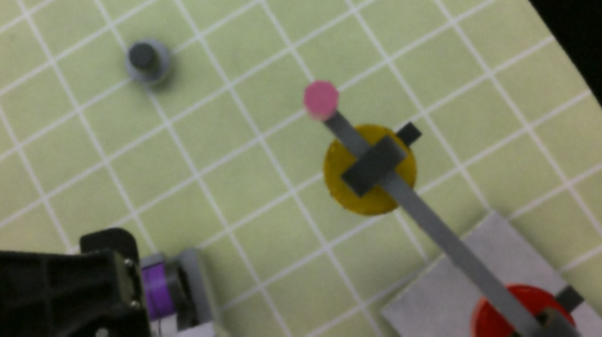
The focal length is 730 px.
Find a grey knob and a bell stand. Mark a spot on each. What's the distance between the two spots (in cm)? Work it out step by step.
Grey knob: pixel (154, 62), depth ~ 46.1 cm
Bell stand: pixel (434, 304), depth ~ 41.9 cm
Gap across the image ~ 21.6 cm
Depth gap = 46.1 - 41.9 = 4.2 cm
Straight-line distance = sqrt(gap across the image**2 + depth gap**2) = sqrt(21.6**2 + 4.2**2) = 22.0 cm
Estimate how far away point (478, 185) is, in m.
0.44
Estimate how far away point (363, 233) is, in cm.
44.5
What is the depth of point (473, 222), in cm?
43.7
